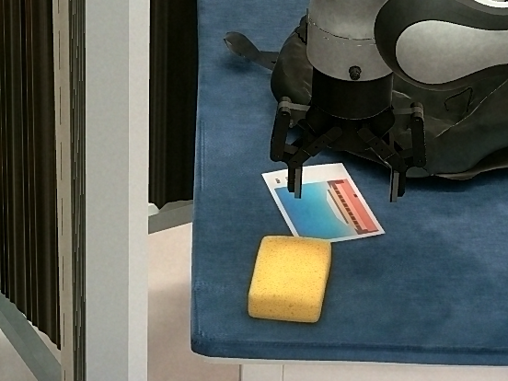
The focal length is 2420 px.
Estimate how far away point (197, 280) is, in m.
2.351
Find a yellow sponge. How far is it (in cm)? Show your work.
Pixel: (283, 284)
Opposite edges: (253, 274), (326, 282)
Span in the image = √((326 - 253)² + (282 - 274)²) = 73 px
Real span ≈ 7.1 cm
Depth = focal length · real span / span in the image = 2420 · 7.1 / 73 = 235.4 cm
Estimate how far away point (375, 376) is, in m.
2.336
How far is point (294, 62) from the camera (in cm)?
259.6
